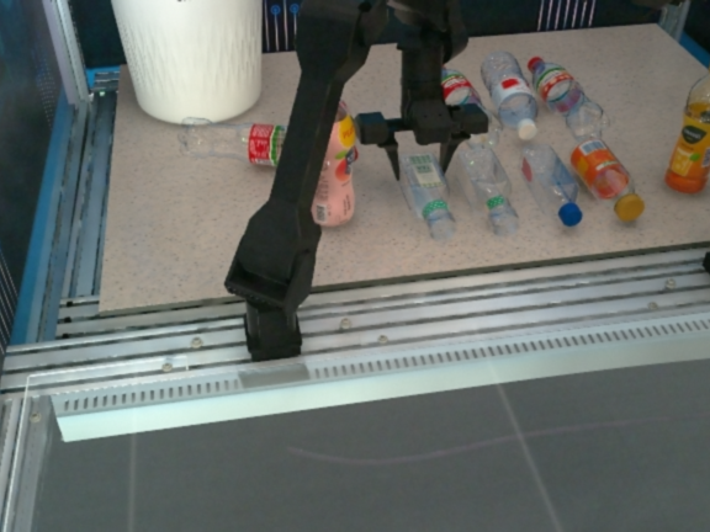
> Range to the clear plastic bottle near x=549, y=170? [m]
About 1.186 m
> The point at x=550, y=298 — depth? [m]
About 1.052 m
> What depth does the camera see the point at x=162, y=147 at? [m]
About 1.326 m
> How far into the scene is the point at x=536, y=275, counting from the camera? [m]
About 1.105 m
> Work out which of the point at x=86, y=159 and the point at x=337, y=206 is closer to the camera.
The point at x=337, y=206
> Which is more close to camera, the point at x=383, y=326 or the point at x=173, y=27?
The point at x=383, y=326
